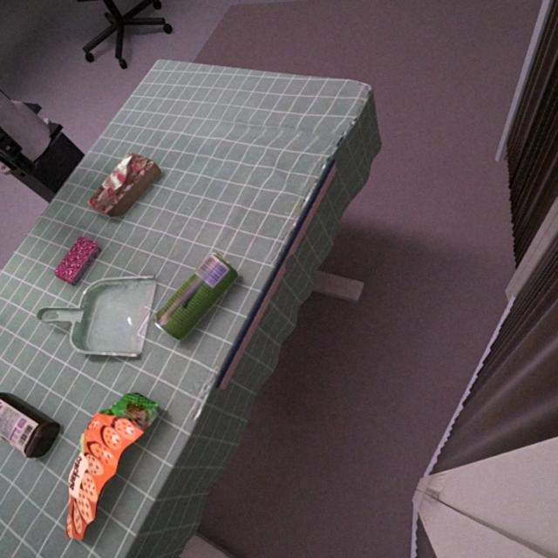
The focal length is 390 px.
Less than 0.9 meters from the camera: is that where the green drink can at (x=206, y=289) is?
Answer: Yes
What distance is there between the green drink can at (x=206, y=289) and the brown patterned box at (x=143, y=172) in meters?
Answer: 0.344 meters
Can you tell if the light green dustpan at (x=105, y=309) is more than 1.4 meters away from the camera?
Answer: No
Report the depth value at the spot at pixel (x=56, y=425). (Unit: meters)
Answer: 0.606 meters
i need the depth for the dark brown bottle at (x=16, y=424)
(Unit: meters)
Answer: 0.597 meters
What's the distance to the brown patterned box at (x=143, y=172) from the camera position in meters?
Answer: 0.786 meters
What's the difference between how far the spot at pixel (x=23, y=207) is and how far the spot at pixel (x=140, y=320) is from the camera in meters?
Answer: 1.453 meters
